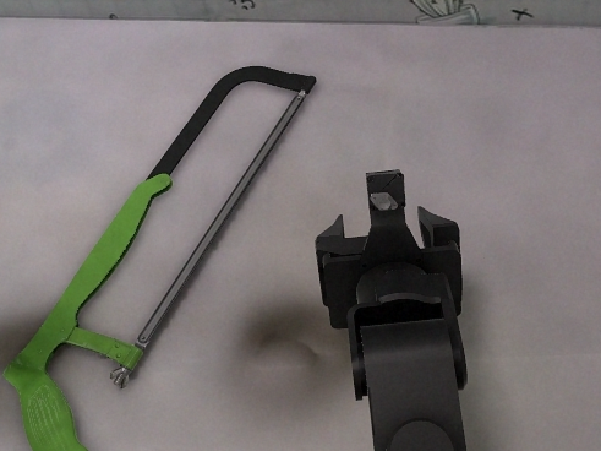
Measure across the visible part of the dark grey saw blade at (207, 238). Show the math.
True size ≈ 30.0 cm
Opposite edges: (140, 343), (301, 95)
Size in pixels = sqrt((301 - 140)^2 + (343 - 95)^2) = 296 px
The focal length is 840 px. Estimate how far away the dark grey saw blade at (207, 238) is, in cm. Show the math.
Depth = focal length * true size / size in pixels = 840 * 30.0 / 296 = 85.1 cm
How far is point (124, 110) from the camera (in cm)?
90.2
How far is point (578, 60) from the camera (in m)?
0.881
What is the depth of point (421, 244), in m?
0.786
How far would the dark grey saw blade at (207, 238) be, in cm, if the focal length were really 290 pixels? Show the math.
Depth = focal length * true size / size in pixels = 290 * 30.0 / 296 = 29.4 cm
